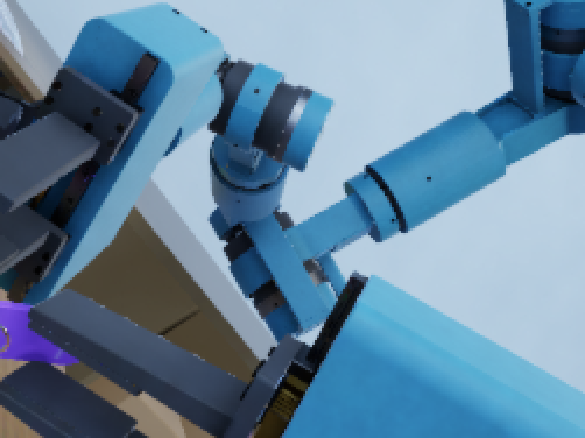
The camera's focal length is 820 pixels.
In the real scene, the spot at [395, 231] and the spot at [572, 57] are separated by 9.5 inches, point to point.
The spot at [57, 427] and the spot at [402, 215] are 24.7 inches apart.
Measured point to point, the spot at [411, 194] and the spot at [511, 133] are 4.9 inches apart.
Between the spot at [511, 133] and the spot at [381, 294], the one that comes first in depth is the spot at [381, 294].
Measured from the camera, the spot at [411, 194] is 32.6 inches away.
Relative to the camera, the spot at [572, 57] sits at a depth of 31.5 inches.
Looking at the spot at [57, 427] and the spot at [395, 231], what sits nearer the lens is the spot at [57, 427].
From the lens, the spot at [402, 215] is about 33.5 inches away.
